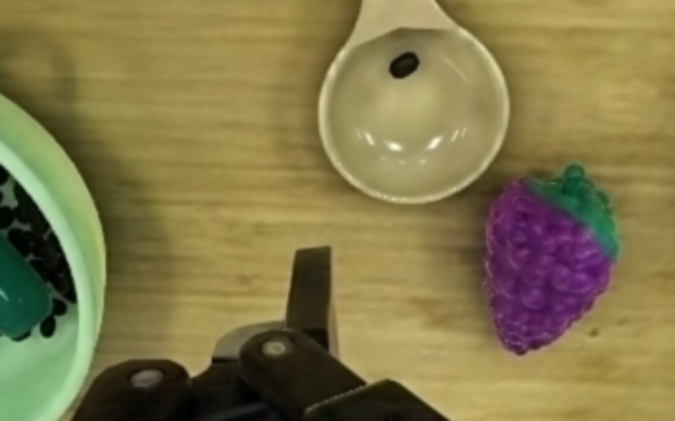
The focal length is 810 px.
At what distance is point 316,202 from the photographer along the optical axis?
0.318 m

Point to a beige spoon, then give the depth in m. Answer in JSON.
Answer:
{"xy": [437, 112], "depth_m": 0.301}

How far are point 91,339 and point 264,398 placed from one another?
183 mm

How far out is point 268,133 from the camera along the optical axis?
0.307 meters

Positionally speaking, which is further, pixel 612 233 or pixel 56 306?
pixel 56 306

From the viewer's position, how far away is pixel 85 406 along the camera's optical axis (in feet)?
0.354

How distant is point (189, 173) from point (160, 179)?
0.45 inches

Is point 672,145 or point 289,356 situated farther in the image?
point 672,145

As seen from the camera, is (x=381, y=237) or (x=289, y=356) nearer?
(x=289, y=356)

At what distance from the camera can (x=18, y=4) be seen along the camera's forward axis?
29.0 centimetres

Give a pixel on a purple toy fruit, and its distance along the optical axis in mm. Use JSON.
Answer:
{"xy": [577, 243], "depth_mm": 276}

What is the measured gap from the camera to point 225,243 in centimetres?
32.6

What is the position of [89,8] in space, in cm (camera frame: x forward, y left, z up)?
(29.0, 8.7, 7.0)

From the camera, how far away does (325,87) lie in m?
0.275

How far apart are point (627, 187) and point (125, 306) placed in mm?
208

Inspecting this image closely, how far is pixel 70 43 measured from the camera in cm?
29.5

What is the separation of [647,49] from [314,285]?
0.201m

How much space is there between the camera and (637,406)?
0.355m

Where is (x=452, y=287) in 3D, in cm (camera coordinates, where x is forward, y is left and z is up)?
(33.3, -4.8, -3.2)
